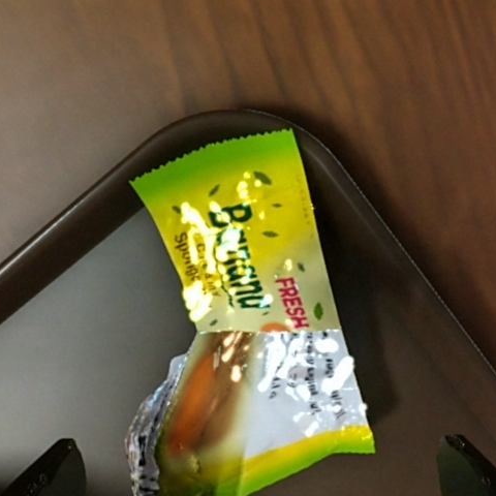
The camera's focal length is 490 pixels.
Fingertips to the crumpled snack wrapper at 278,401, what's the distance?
~0.079 m
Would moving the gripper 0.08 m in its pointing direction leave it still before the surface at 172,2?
yes
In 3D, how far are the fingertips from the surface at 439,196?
~0.118 m
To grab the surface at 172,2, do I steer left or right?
left
